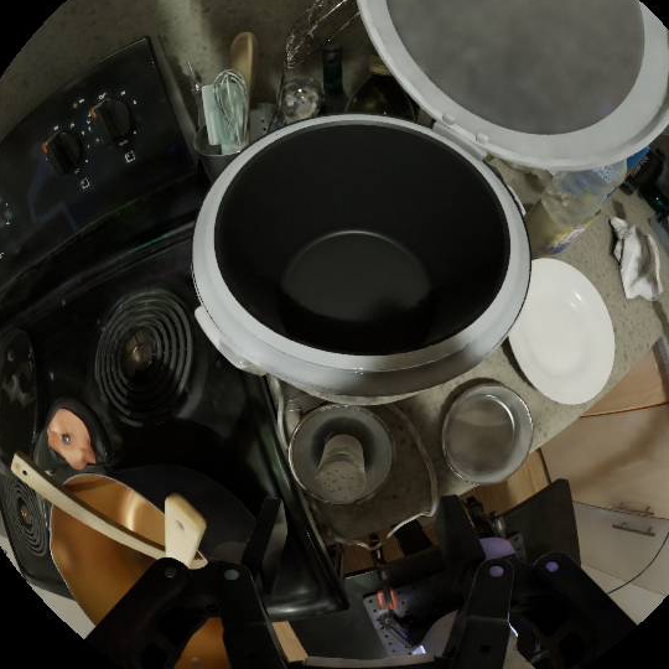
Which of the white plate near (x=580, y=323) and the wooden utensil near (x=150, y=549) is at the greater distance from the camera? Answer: white plate
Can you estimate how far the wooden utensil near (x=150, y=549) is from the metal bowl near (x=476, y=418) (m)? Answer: 0.411
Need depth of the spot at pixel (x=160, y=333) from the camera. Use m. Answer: 0.357
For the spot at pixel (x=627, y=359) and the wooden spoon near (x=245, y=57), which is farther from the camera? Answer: spot at pixel (x=627, y=359)
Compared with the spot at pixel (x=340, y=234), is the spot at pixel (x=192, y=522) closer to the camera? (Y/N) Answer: Y
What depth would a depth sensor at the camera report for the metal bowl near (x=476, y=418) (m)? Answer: 0.343
